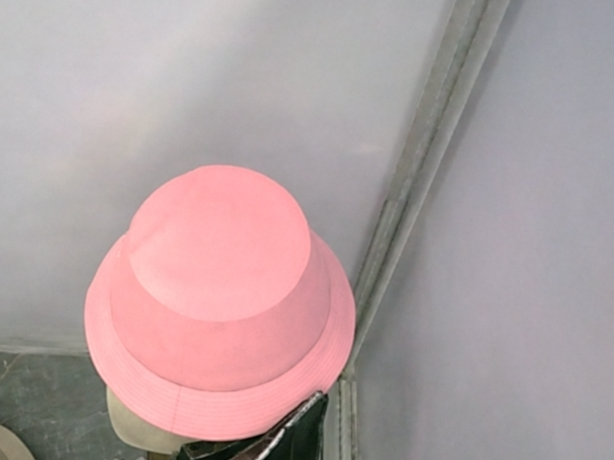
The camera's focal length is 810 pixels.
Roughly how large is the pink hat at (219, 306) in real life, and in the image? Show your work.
Real span ≈ 21.0 cm
Edge pixels: (109, 386), (318, 235)
Apparent span = sqrt((318 - 109)^2 + (386 - 235)^2) = 258 px
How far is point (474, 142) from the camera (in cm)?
67.3
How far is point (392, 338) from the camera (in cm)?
96.7
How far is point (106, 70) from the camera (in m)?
0.693
